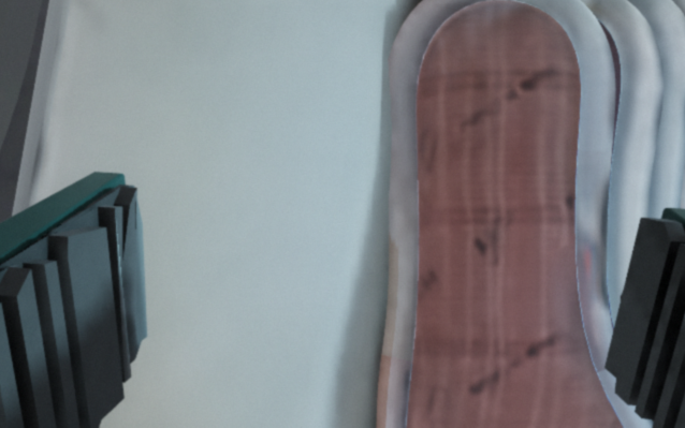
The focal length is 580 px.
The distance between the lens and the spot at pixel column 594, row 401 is 18.5 cm.
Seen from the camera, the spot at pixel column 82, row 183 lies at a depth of 7.2 cm.
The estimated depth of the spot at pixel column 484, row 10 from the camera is 19.4 cm.
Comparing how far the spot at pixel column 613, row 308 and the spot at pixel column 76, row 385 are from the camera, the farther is the spot at pixel column 613, row 308.
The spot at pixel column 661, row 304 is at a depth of 6.9 cm.
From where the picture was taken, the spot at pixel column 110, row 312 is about 6.6 cm away.
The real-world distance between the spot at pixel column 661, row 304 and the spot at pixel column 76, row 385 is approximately 6.7 cm.
